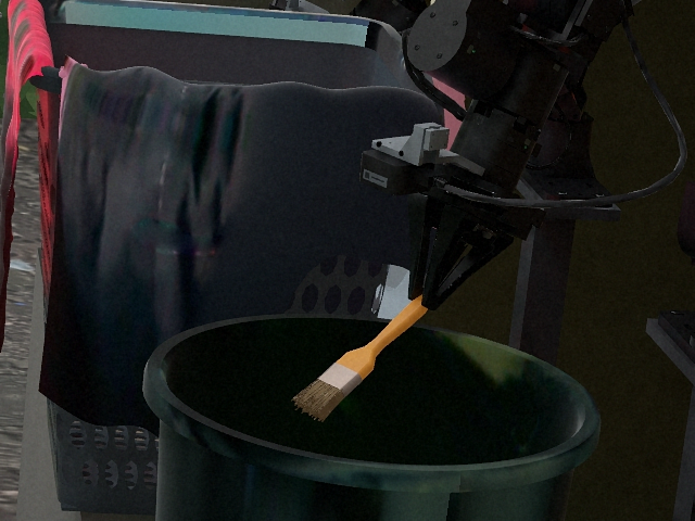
How far do you reckon the small yellow paint brush at (340,375) is from point (430,16)?
about 0.27 m
depth from camera for the small yellow paint brush at (340,375)
about 1.99 m
Find the depth of point (85,326).
about 2.14 m
How much distance separates the camera from point (430,16)?
about 1.98 m
Straight-line distance, point (438,459) to point (563,134)?
about 0.69 m
Determine whether point (438,459) is positioned farther from the camera than point (346,33).
no
How far does point (245,75) lie from the point of view of this shot?
about 2.49 m
What's the distance between point (245,75) and point (363,122)?
about 0.36 m
